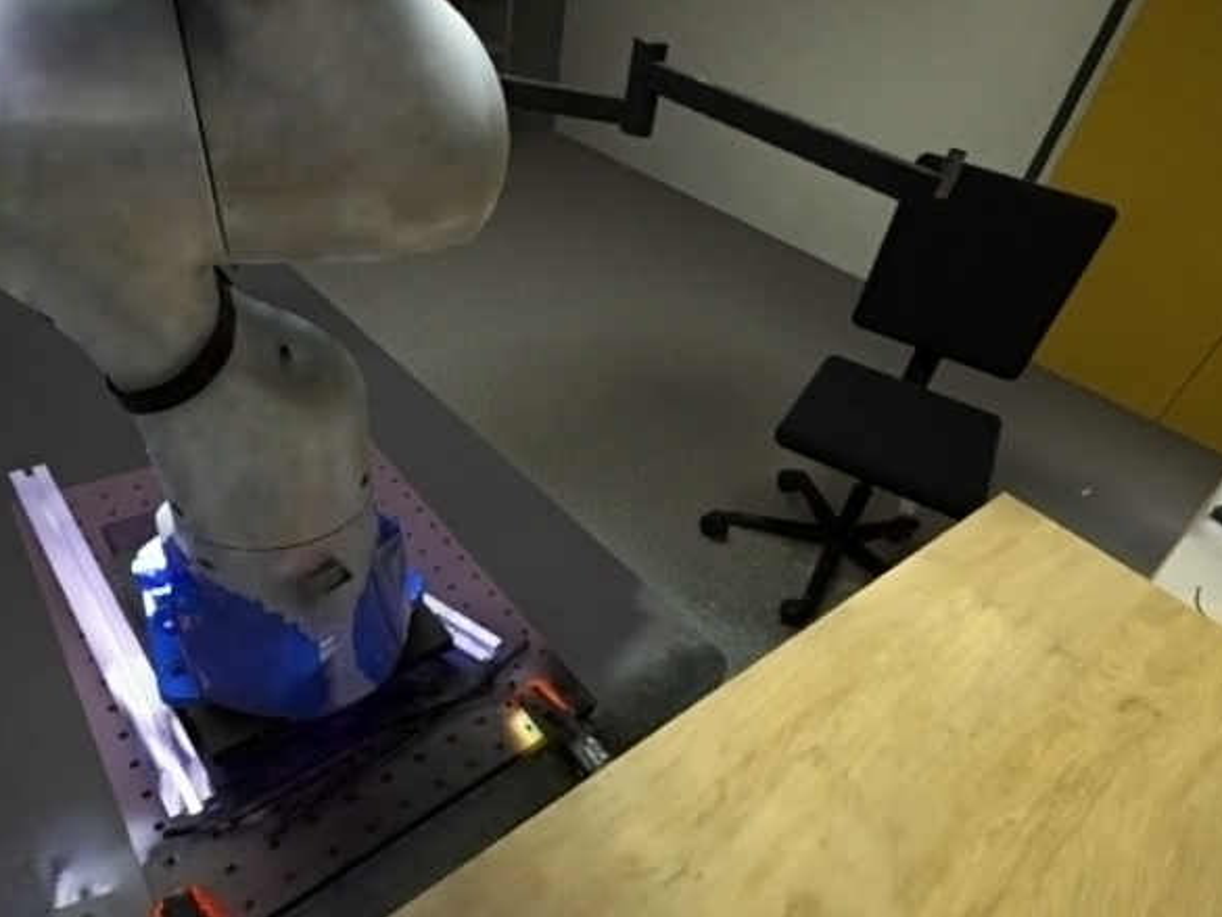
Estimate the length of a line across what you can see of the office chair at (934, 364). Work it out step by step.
Actual span ≈ 111.6 cm
Opposite edges: (779, 613), (1046, 186)
Apparent span = √((1046 − 779)² + (613 − 186)²) = 504 px
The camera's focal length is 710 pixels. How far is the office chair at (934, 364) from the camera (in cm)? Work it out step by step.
Distance = focal length × actual span / apparent span = 710 × 111.6 / 504 = 157.2 cm
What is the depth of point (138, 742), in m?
0.446
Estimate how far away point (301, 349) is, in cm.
35.3
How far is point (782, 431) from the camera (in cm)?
160.9
